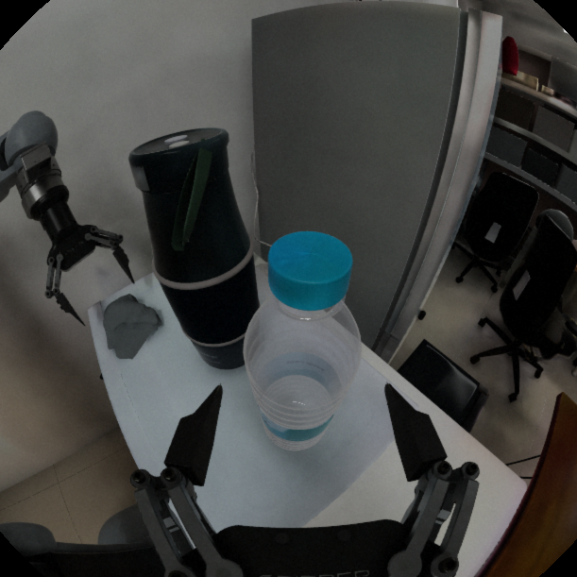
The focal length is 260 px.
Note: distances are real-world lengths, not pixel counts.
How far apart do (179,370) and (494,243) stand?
6.658ft

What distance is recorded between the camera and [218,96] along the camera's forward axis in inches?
23.76

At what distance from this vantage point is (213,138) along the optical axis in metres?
0.142

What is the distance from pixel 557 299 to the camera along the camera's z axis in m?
0.732

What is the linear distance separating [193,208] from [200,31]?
0.742 m

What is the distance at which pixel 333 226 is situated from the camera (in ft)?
2.088

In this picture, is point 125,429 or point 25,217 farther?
point 25,217

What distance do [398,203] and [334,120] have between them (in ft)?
0.731

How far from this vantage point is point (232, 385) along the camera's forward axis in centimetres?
29.1

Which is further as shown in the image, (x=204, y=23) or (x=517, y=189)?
(x=517, y=189)

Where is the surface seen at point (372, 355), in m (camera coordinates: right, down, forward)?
(0.208, 0.166, 0.608)

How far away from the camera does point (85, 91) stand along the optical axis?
0.362 metres

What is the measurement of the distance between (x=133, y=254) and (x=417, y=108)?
33.04 inches

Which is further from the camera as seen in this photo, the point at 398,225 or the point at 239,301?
the point at 398,225

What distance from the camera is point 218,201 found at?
0.561 feet

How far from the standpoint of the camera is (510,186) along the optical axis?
113.8 centimetres

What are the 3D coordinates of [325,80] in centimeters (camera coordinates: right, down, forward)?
(7.5, -43.3, 41.8)
